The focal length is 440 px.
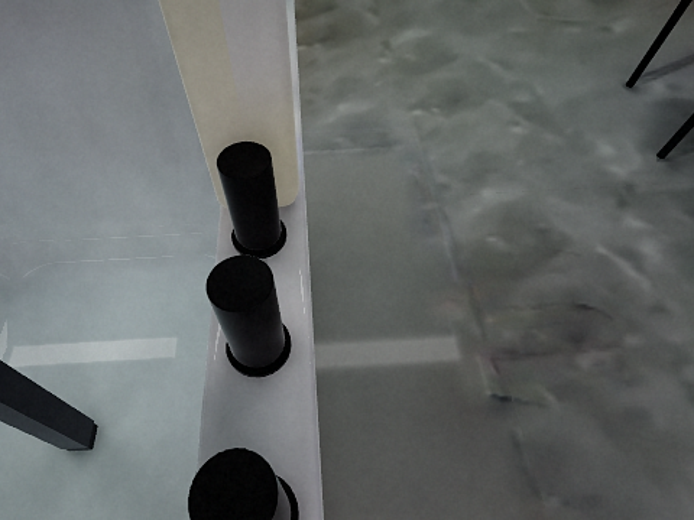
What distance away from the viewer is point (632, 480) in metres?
0.807

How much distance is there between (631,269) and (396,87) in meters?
0.849

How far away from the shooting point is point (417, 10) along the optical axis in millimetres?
1740

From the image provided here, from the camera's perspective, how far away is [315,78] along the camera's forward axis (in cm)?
147.0

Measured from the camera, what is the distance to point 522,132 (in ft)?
4.387

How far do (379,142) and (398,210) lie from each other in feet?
0.861

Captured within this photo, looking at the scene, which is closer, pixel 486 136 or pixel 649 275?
pixel 649 275

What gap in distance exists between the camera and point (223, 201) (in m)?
0.363

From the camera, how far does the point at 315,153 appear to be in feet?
4.135

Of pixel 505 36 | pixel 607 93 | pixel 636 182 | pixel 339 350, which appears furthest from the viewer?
pixel 505 36

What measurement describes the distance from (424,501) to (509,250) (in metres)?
0.594

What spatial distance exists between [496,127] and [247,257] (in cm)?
126.6

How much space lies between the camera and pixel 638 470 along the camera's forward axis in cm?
81.7

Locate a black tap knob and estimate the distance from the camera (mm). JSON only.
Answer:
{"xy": [247, 166], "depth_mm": 287}

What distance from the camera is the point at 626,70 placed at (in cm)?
153.2

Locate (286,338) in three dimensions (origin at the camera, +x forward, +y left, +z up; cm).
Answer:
(30.5, 4.2, -5.5)

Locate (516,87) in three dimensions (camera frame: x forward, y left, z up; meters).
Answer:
(1.464, -0.537, 0.551)

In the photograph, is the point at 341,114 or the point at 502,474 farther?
the point at 341,114
